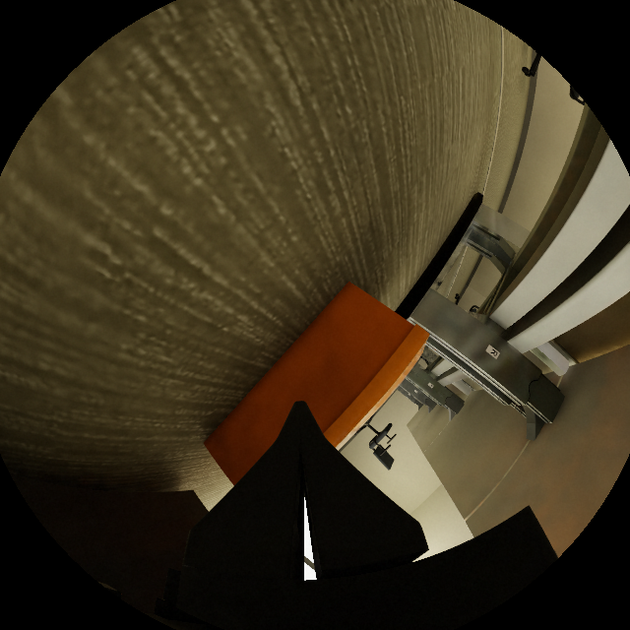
(1) Point (466, 445) is how far from the camera?
(a) 176.6 centimeters
(b) 103.7 centimeters
Solution: (b) 103.7 centimeters
(2) So how far away from us is point (174, 268) in this picture?
(a) 16.8 centimeters
(b) 8.8 centimeters
Solution: (a) 16.8 centimeters
(3) If you stretched a string from the orange box lid located at (375, 387) straight to point (466, 445), how long would it be?
(a) 125.5 centimeters
(b) 78.4 centimeters
(c) 30.6 centimeters
(d) 49.0 centimeters
Solution: (a) 125.5 centimeters
(4) Estimate how far from the lens the orange box lid located at (375, 387) is.
(a) 96.3 centimeters
(b) 46.1 centimeters
(c) 31.9 centimeters
(d) 66.6 centimeters
Solution: (c) 31.9 centimeters
